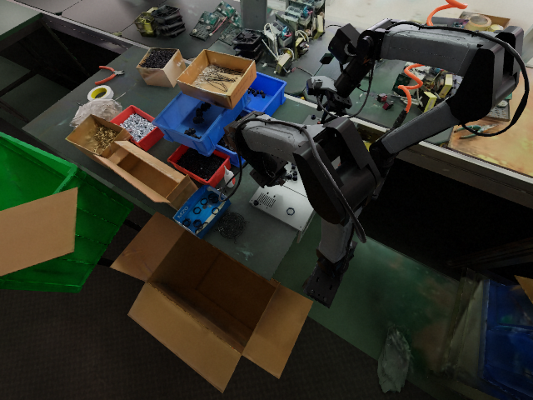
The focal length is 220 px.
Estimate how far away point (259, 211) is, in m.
0.730
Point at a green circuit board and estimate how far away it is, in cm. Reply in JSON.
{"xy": [210, 19], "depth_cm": 119.7}
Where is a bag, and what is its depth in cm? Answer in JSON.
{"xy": [400, 337], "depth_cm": 115.3}
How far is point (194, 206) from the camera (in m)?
0.749
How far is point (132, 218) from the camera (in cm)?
160.7
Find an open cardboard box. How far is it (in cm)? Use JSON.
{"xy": [186, 284], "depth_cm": 122.2}
